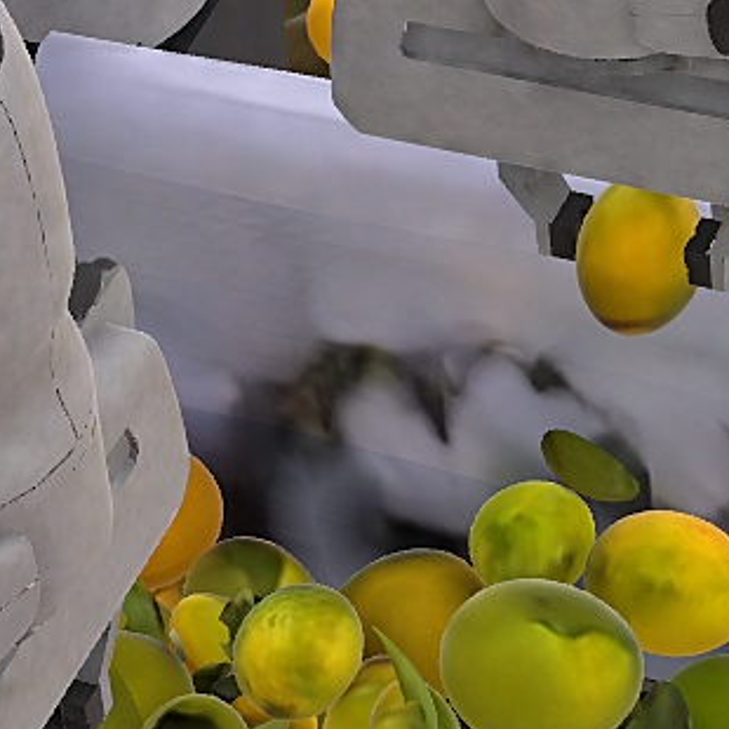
the point at [88, 67]–the orange at [643, 273] distance (metres) ... 0.3
the orange at [643, 273] distance to camera (metres) ... 1.6
distance camera to the point at [379, 560] (metres) ... 1.9
the point at [511, 645] distance from lens (metres) ... 1.8
3D dist the point at [511, 645] to the point at [379, 560] (metres) ... 0.1
